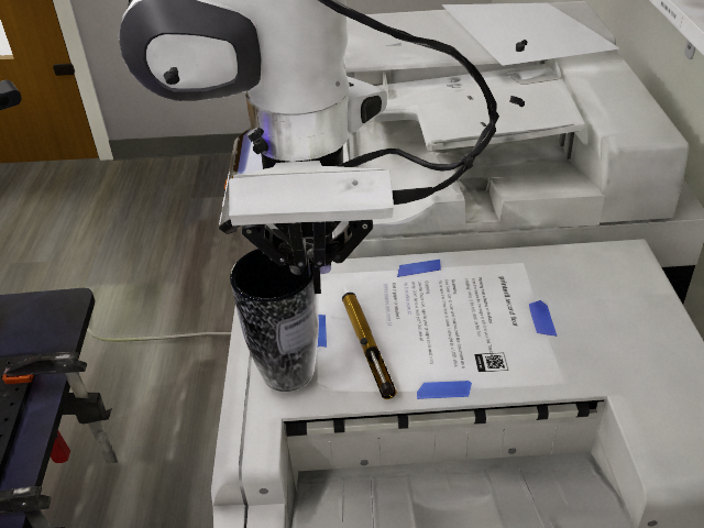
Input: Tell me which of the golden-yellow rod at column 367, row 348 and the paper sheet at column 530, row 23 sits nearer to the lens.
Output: Closer: the golden-yellow rod
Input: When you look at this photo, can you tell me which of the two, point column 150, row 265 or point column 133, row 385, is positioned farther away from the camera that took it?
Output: It's point column 150, row 265.
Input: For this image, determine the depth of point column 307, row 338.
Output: About 0.788 m from the camera.
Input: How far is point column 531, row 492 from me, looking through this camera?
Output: It's roughly 0.808 m from the lens.
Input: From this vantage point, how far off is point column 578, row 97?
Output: It's roughly 1.088 m from the lens.
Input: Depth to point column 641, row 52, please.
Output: Maybe 1.474 m.
